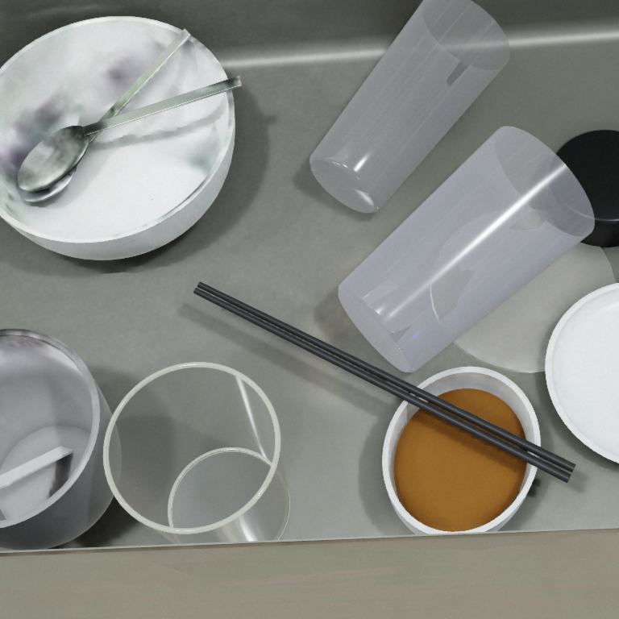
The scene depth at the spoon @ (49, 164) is 0.704 metres.
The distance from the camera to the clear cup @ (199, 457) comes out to 0.638 metres.
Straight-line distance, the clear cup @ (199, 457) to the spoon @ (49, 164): 0.215 metres.
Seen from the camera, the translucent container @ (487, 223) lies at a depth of 0.607 metres.
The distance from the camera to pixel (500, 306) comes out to 0.666 metres.
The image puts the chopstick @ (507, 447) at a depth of 0.583 metres.
